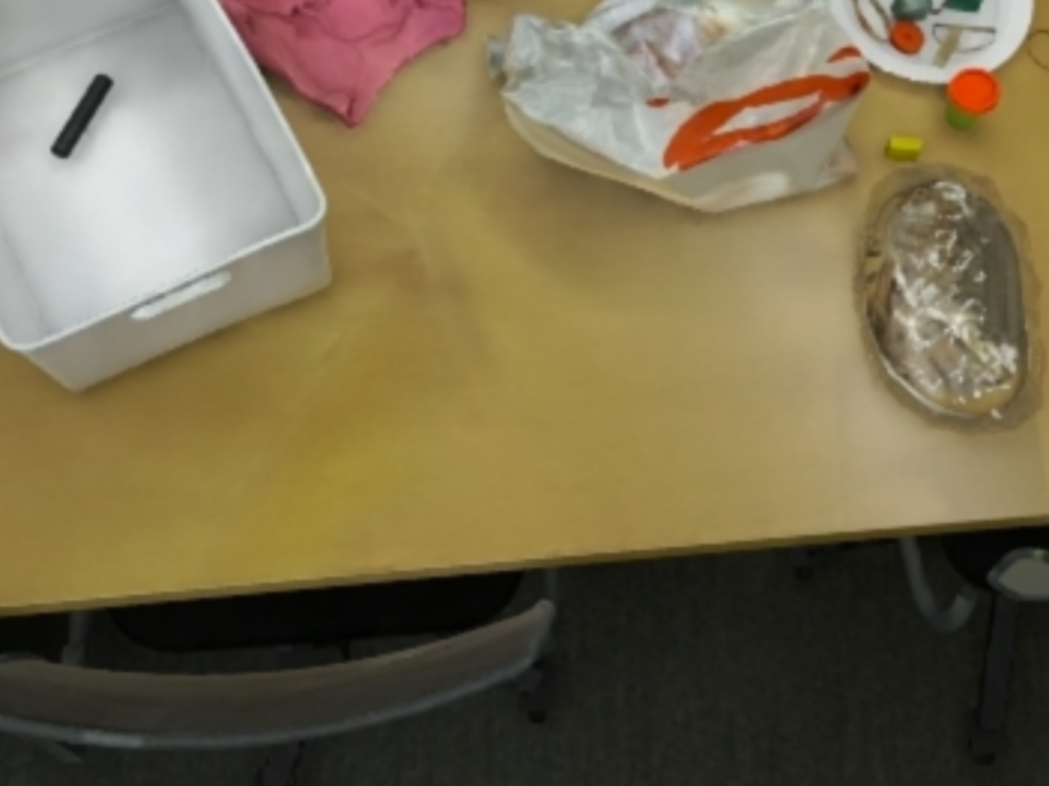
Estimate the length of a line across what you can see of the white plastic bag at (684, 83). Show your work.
True size ≈ 33.7 cm
Edges: (511, 124), (854, 44)
Size in pixels = √((854 − 511)² + (124 − 44)²) = 352 px
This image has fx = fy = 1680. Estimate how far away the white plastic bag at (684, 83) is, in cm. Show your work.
Distance from the camera = focal length × true size ÷ size in pixels = 1680 × 33.7 ÷ 352 = 160.8 cm
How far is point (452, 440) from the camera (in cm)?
153.3
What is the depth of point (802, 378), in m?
1.595
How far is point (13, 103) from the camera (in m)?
1.618
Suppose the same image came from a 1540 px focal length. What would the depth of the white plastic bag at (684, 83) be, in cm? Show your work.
Distance from the camera = focal length × true size ÷ size in pixels = 1540 × 33.7 ÷ 352 = 147.4 cm
